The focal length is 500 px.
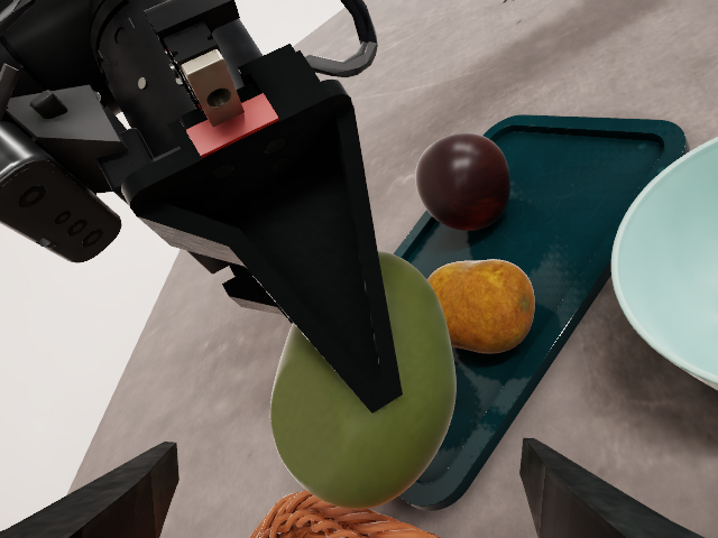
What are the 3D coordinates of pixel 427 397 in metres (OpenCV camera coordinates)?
(0.020, 0.037, 0.146)

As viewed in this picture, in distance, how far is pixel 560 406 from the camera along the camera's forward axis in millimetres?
249

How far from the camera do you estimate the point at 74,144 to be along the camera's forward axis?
163 millimetres

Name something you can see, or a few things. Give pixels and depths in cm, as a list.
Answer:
- dark red fruit (454, 175): 31.4 cm

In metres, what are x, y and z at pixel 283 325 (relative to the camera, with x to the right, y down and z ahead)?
(-0.067, 0.051, 0.455)

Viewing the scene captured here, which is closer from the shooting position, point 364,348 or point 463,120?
point 364,348

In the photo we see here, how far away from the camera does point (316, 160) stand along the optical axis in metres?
0.151

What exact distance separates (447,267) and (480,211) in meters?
0.052

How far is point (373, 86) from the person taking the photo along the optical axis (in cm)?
63.3

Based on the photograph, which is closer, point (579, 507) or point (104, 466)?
point (579, 507)

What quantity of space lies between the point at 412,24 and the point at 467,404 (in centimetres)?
55.9

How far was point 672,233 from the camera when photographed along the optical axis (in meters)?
0.224

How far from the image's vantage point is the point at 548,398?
0.256 m

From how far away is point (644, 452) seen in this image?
0.214 meters

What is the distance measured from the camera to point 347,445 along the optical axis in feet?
0.469

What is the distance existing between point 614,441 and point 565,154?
0.201m

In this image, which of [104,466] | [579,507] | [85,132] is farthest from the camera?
[104,466]
